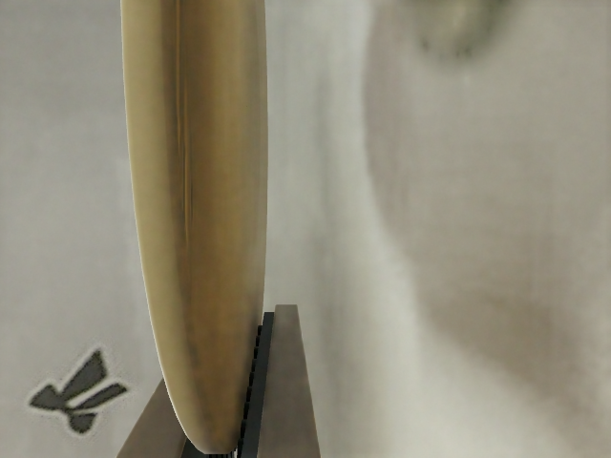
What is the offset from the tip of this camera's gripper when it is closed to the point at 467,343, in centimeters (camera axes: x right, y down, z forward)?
(4.5, -0.1, 1.4)

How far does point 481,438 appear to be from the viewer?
0.396 feet

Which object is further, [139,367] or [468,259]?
[139,367]

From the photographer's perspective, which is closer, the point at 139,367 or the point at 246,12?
the point at 246,12

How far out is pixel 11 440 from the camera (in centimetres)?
29.5

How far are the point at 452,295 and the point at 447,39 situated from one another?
54mm

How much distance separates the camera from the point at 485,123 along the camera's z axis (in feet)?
0.354

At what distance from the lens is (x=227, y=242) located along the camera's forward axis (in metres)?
0.066

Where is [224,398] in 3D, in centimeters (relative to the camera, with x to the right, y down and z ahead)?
(-0.9, 1.9, 6.4)

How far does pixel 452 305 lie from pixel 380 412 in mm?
55

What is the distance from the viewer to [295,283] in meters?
0.222

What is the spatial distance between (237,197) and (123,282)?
0.847 ft

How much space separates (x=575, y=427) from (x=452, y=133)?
0.196 ft

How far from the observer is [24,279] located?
0.970ft

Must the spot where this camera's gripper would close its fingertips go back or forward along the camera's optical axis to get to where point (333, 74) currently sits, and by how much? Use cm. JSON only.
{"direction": "forward", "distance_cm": 6.1}

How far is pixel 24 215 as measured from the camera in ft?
0.968

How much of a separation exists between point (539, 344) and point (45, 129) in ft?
0.905

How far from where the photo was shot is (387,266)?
5.94 inches

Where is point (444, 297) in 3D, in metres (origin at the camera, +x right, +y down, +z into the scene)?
(0.031, 0.015, 0.127)

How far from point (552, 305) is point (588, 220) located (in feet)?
0.056

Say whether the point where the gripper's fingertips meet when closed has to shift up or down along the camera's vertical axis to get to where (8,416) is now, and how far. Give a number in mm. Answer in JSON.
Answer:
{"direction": "down", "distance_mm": 73}

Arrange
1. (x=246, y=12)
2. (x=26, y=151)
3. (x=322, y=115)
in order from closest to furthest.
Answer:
(x=246, y=12)
(x=322, y=115)
(x=26, y=151)

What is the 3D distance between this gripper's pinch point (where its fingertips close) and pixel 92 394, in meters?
0.237

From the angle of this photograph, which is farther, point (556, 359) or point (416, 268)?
point (416, 268)

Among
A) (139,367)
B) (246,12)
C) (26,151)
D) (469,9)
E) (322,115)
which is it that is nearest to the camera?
(246,12)

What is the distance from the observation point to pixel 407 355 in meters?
0.146

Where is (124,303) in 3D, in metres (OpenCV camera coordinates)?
(-0.101, 0.042, 0.314)
